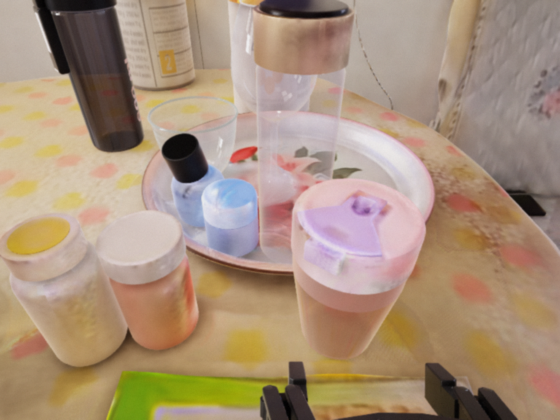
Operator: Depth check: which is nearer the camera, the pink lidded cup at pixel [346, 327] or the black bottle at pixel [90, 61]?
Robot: the pink lidded cup
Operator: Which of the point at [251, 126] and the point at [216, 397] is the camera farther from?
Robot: the point at [251, 126]
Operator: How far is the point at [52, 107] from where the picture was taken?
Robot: 23.9 inches
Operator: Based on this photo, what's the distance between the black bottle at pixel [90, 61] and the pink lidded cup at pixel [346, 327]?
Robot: 15.8 inches
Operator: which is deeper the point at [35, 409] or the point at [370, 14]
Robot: the point at [370, 14]
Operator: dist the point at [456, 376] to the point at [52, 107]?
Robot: 26.9 inches
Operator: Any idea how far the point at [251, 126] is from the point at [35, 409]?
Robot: 15.8 inches
